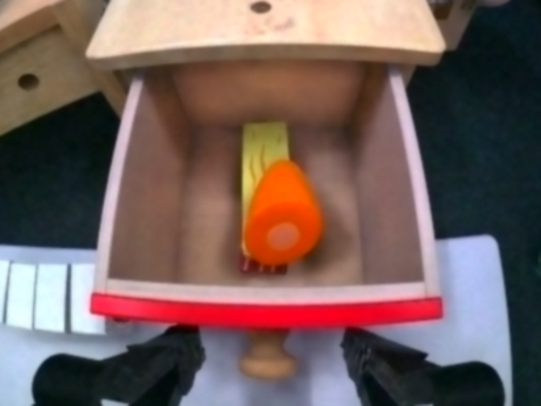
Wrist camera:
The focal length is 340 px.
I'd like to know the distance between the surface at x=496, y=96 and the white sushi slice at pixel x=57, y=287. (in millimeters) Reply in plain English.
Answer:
I'd say 345 millimetres.
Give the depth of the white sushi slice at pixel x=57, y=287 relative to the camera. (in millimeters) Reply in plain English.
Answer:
Roughly 149 millimetres from the viewpoint.
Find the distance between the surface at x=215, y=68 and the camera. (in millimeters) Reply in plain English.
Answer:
164 millimetres, roughly.
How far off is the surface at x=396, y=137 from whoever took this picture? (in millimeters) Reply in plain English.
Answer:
It's roughly 124 millimetres from the lens.
